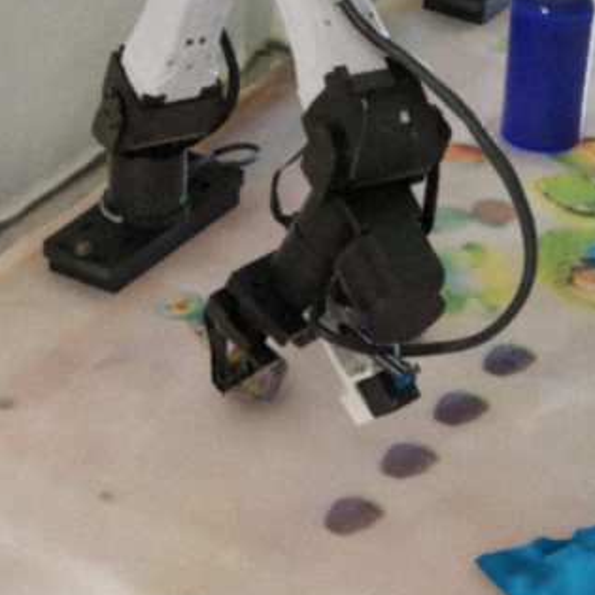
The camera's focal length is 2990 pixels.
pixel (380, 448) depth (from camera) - 2.15 m
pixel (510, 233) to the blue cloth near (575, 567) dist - 0.50 m
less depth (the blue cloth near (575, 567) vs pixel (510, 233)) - The blue cloth near (575, 567)
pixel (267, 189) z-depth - 2.48 m
